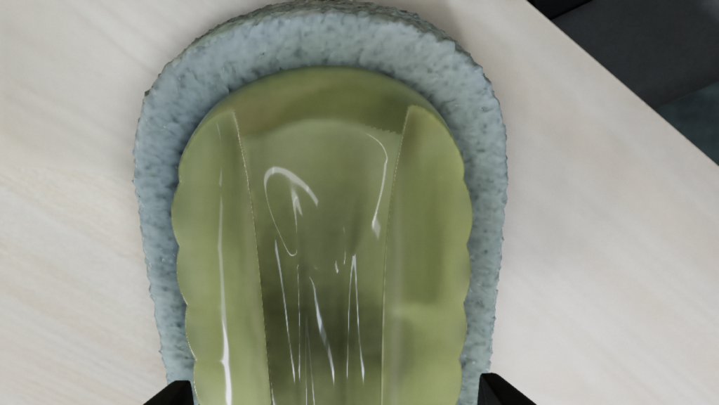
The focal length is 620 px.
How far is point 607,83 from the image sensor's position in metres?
0.145

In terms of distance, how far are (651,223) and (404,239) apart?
3.00 inches

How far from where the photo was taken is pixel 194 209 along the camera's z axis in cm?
12.3

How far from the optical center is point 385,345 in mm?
127

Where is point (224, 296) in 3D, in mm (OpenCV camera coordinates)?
(-28, 20, 130)

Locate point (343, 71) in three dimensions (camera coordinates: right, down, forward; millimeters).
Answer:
(-3, -24, 114)

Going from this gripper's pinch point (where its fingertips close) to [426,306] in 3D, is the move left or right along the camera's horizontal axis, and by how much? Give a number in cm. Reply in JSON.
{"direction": "right", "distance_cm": 1.8}

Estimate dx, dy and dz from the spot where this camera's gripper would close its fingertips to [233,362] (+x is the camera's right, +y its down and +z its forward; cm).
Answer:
(-2.4, -0.2, 2.3)

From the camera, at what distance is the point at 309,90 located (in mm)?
109

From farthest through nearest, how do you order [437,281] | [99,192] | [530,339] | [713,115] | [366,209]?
[713,115] → [530,339] → [99,192] → [437,281] → [366,209]

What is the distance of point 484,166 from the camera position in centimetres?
12.7

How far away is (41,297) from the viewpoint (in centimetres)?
16.2

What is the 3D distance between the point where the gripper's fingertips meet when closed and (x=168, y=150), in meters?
0.059

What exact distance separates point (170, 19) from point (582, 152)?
0.101 metres

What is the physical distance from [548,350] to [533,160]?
58 mm

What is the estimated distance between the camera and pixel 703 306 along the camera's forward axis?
171 millimetres

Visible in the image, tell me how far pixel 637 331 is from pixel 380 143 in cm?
11.2

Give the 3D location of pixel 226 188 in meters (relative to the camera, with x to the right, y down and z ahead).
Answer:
(-0.026, -0.003, 0.120)

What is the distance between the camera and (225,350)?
136 mm

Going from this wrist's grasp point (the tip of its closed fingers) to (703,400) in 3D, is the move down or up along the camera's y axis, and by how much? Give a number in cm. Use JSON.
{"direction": "down", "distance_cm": 2.2}

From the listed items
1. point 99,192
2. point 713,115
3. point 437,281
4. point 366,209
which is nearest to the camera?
point 366,209

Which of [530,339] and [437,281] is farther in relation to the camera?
[530,339]

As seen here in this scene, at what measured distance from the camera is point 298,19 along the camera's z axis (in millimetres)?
114

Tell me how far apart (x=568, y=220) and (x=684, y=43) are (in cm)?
49.7

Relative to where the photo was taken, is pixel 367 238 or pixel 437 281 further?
pixel 437 281

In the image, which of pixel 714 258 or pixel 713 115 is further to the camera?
pixel 713 115

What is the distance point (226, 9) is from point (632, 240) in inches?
4.57
